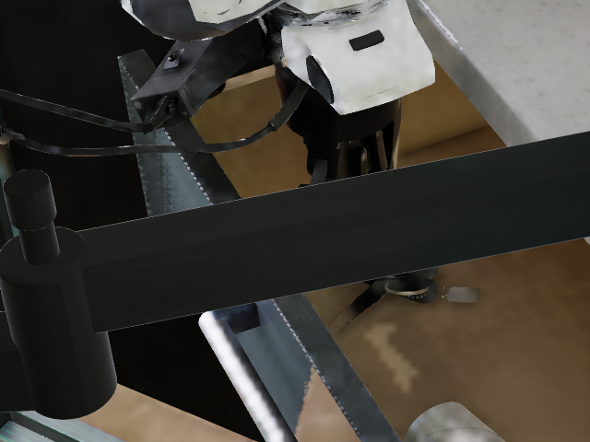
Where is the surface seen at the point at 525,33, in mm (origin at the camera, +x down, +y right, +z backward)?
(-116, 143, -1440)

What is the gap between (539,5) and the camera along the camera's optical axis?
1.462m

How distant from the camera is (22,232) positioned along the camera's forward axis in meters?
0.641

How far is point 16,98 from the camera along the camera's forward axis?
4.465ft

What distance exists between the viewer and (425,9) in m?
1.478

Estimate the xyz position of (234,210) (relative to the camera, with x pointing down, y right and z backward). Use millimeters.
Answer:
(-3, -17, -657)

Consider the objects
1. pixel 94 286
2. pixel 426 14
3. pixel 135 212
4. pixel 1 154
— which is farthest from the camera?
pixel 135 212

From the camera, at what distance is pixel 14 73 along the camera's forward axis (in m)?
1.861

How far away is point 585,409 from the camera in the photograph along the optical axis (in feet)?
4.656

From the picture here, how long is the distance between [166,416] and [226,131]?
0.215 m

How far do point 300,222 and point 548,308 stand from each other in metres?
0.862

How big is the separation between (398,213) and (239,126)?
0.923m

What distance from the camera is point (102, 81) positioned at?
1.898m

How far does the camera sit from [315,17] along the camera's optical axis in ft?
4.494

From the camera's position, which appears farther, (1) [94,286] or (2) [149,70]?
(2) [149,70]

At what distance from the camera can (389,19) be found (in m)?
1.379

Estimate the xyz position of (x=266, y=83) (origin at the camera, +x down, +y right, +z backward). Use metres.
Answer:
(-0.093, -0.019, -1.559)

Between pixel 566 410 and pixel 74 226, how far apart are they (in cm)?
66.3

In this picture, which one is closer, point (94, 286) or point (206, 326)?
point (94, 286)

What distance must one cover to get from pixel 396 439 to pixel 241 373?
134 millimetres

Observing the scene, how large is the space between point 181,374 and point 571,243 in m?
0.649

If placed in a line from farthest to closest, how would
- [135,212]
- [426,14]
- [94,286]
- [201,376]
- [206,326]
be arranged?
[201,376], [135,212], [426,14], [206,326], [94,286]
